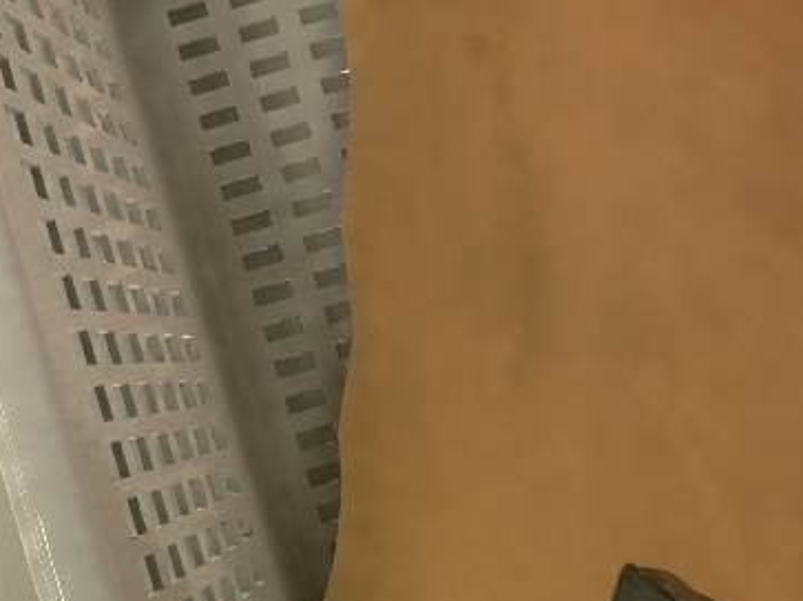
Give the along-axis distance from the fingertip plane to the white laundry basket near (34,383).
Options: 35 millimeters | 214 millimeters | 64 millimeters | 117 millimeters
64 millimeters

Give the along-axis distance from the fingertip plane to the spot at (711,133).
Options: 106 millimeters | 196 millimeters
106 millimeters

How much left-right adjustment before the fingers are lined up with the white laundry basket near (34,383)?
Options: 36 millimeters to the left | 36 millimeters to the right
36 millimeters to the left

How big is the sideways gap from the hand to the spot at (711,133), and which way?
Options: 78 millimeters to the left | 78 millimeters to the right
78 millimeters to the right

